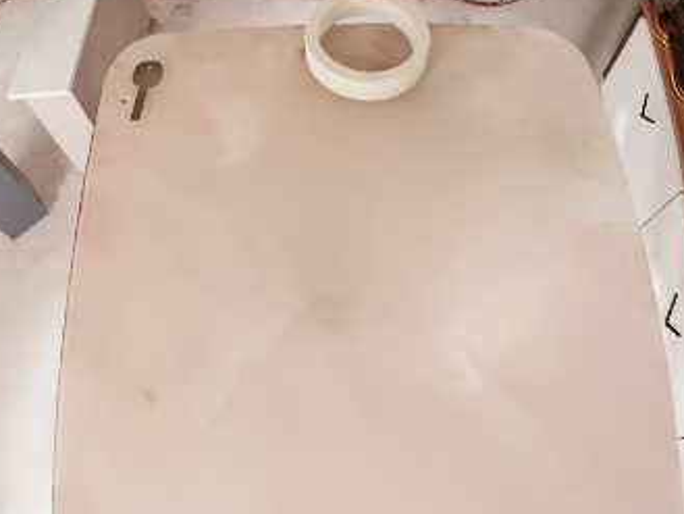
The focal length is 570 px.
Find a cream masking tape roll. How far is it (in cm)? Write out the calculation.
Pixel: (412, 26)
Endpoints: (306, 44), (430, 44)
Apparent size = 430 - 306 = 124 px
True size ≈ 9.0 cm
Depth = focal length × true size / apparent size = 570 × 9.0 / 124 = 41.4 cm
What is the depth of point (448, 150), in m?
0.386
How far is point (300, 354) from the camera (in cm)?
33.2
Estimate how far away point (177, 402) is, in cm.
32.2
